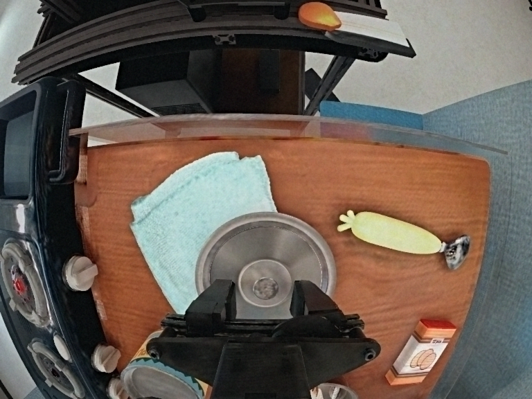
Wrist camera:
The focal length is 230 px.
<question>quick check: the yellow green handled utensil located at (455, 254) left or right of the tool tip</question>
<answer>Right.</answer>
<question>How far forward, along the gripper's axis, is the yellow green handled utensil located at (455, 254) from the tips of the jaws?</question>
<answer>0.6 cm.</answer>
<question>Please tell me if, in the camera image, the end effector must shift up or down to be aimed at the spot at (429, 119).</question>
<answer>Up.</answer>
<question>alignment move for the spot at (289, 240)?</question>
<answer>1.7 cm to the right; 3.4 cm up.</answer>
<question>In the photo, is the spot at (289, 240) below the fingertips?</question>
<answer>No.</answer>
